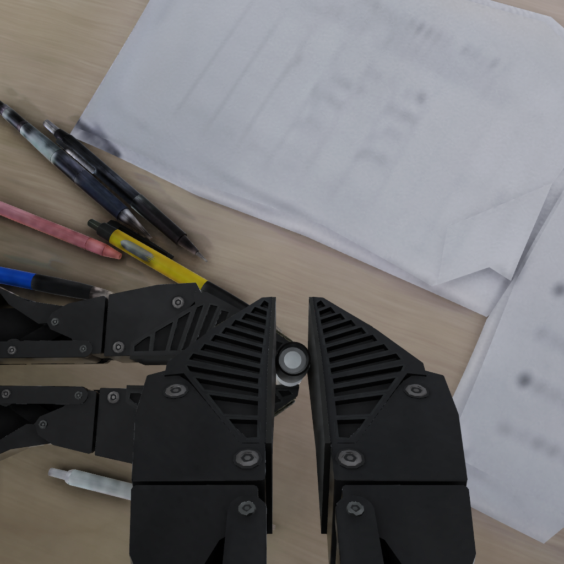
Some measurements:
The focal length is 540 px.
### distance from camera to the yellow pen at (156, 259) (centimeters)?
35.0

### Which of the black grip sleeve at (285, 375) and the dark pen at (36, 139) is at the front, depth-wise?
black grip sleeve

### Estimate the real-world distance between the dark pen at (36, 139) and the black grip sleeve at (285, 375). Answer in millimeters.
302

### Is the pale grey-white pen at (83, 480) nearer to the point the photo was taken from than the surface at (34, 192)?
yep

